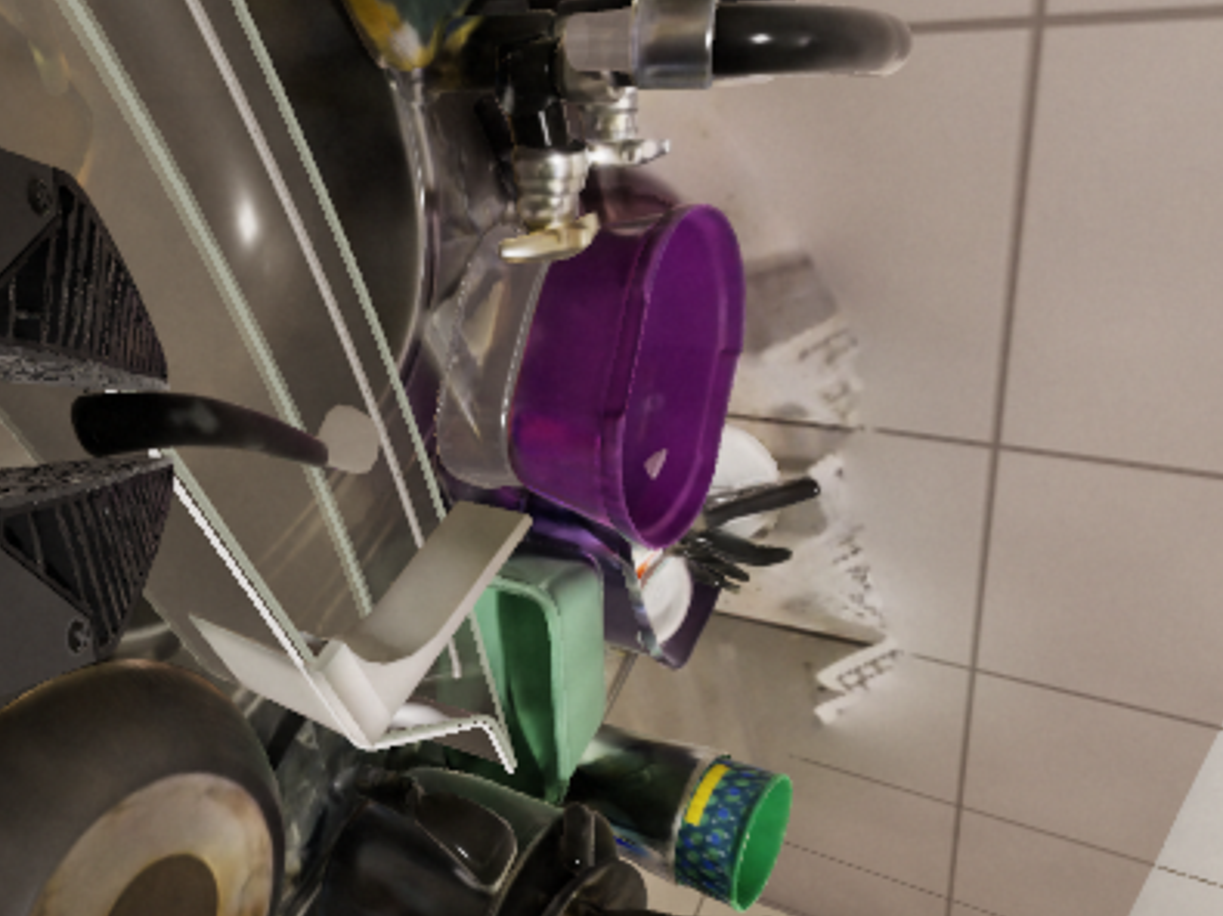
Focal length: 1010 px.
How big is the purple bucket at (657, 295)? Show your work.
Actual size ≈ 16.1 cm
Edges: (594, 519), (663, 213)
Size in the image = √((663 − 594)² + (519 − 213)²) = 314 px
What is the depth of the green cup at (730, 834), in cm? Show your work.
Actual size ≈ 8.9 cm
Edges: (710, 897), (754, 764)
Size in the image = √((754 − 710)² + (897 − 764)²) = 140 px
Distance from the camera = focal length × actual size ÷ size in the image = 1010 × 8.9 ÷ 140 = 64.2 cm
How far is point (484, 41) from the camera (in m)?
0.465
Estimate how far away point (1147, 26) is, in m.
0.435
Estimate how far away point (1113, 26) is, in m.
0.441
